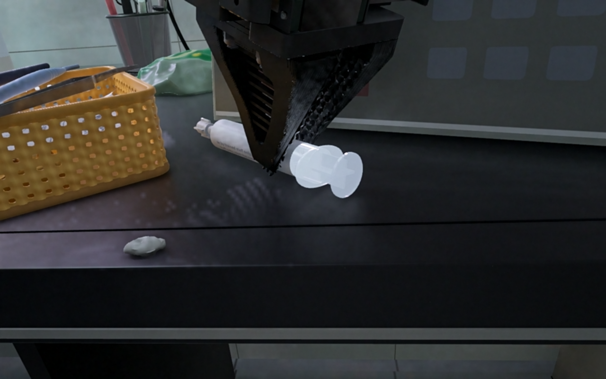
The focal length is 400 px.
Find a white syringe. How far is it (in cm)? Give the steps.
Location: (341, 175)
Endpoints: (284, 156), (360, 178)
Size in the image = √((360 − 284)² + (178 − 156)²) = 79 px
True size ≈ 3.9 cm
Distance from the camera = focal length × true size ÷ size in the image = 400 × 3.9 ÷ 79 = 19.7 cm
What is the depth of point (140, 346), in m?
0.538
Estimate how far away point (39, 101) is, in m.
0.193
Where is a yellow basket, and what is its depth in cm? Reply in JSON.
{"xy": [104, 153], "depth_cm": 20.8}
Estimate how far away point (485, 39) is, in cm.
21.7
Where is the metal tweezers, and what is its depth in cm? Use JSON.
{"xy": [62, 91], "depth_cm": 20.7}
